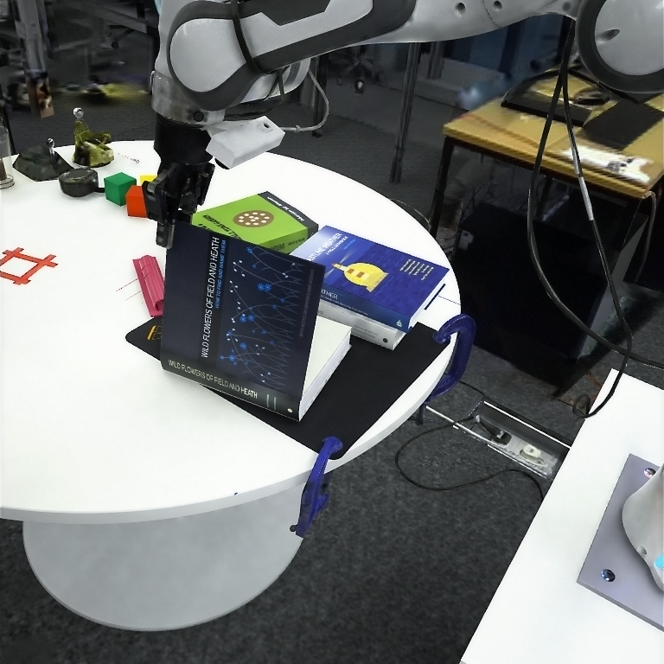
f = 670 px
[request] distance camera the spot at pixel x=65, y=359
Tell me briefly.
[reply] Looks like 104.9 cm.
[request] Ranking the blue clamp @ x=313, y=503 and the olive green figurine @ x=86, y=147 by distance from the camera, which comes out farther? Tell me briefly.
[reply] Farther: the olive green figurine
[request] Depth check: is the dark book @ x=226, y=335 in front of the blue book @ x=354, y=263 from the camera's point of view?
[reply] Yes
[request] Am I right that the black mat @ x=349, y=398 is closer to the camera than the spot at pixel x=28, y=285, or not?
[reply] Yes
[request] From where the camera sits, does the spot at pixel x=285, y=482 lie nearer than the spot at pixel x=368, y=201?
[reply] Yes
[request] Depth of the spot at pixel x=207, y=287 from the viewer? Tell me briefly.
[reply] Maybe 93.9 cm.
